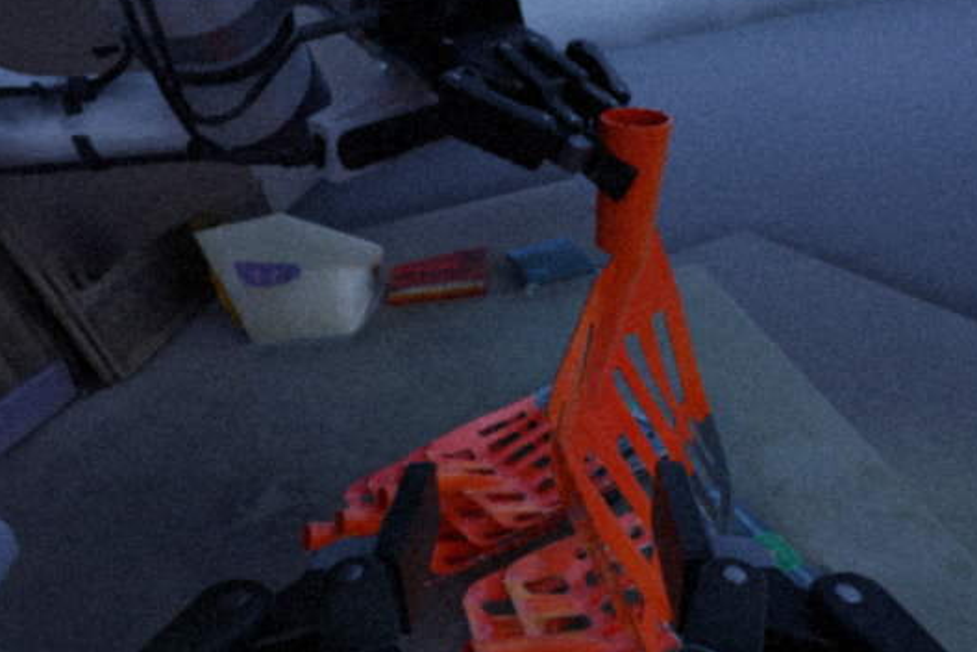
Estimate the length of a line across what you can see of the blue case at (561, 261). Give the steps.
True size ≈ 22.8 cm
Endpoints: (518, 273), (588, 255)
Apparent size = √((588 - 518)² + (273 - 255)²) = 72 px
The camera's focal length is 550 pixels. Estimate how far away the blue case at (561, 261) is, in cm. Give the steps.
Depth = focal length · true size / apparent size = 550 · 22.8 / 72 = 174.2 cm
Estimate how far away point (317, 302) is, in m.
1.526
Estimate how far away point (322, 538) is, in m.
0.777
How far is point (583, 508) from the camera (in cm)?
27.5
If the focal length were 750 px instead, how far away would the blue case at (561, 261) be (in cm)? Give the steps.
Depth = focal length · true size / apparent size = 750 · 22.8 / 72 = 237.5 cm
